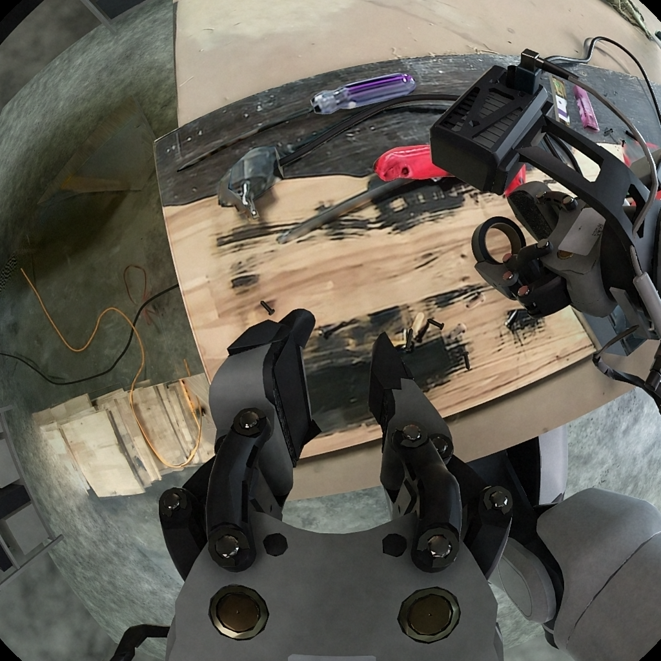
Is 160mm more than the distance from the fingertips to the long thin multicoloured bar located at (565, 120)? Reply YES or NO.
NO.

Sideways move to line up with the purple handled screwdriver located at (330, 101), please.
Left 9mm.

The gripper must shift which way to line up with the black power cord located at (248, 181), left or right?
Left.

Determine the axial distance between the fingertips and the black tape roll.
Approximately 125mm.

How much more forward travel do the fingers need to be level with the pink rectangular block located at (589, 124)?
Approximately 223mm.

depth from camera for the black power cord located at (248, 181)
Approximately 227mm.

Suppose you drive the end effector forward by 300mm. Would you still come up short of the purple handled screwdriver? Reply YES or NO.
NO.

